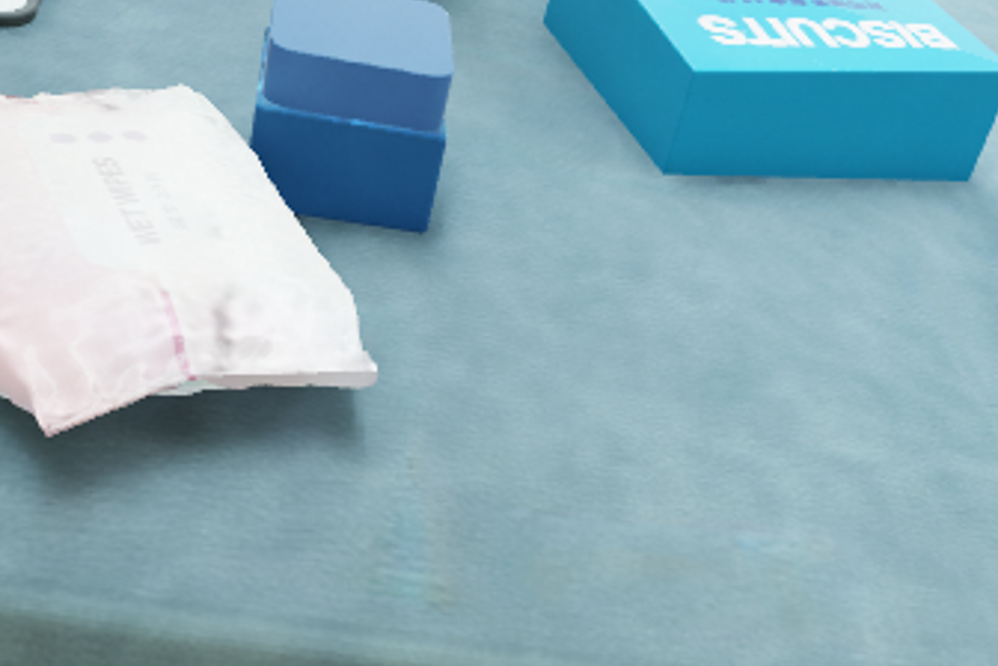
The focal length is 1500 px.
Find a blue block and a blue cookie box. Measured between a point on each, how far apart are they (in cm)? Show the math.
Blue block: pixel (378, 96), depth: about 48.9 cm
Blue cookie box: pixel (812, 63), depth: about 61.5 cm
Gap in the image plane: about 15.5 cm
Depth gap = 61.5 - 48.9 = 12.6 cm
Distance = sqrt(gap in the image plane^2 + depth gap^2) = sqrt(15.5^2 + 12.6^2) = 20.0 cm
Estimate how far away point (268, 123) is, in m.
0.49
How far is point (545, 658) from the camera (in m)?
0.38
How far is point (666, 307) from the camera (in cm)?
53.0
